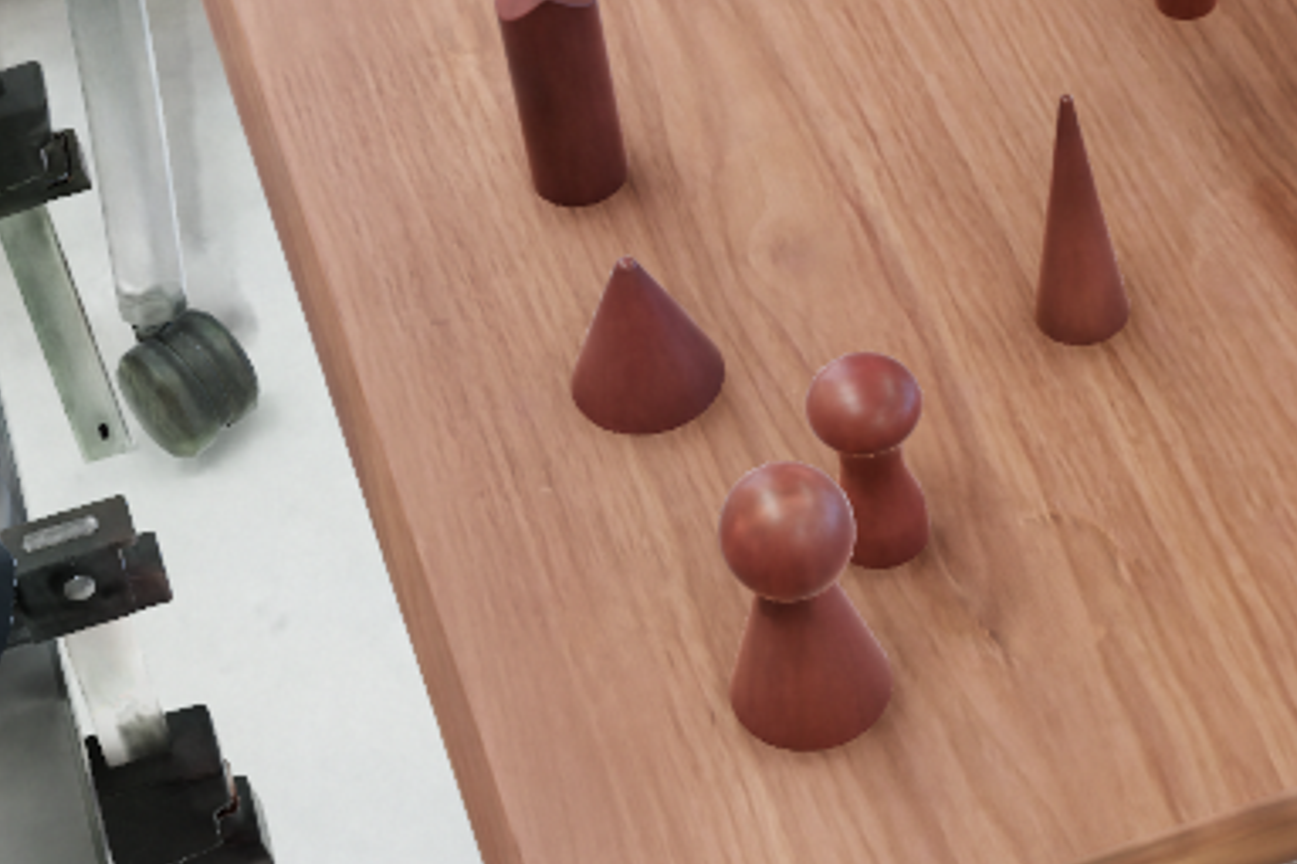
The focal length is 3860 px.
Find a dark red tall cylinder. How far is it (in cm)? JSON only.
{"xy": [546, 28], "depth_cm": 99.6}
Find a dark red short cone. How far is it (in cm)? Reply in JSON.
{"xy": [668, 384], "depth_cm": 97.5}
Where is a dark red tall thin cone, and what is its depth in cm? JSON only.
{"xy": [1088, 303], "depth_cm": 97.3}
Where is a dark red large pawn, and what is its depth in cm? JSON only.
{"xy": [773, 520], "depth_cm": 86.0}
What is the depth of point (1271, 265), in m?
0.993
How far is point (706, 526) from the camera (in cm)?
95.6
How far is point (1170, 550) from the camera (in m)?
0.931
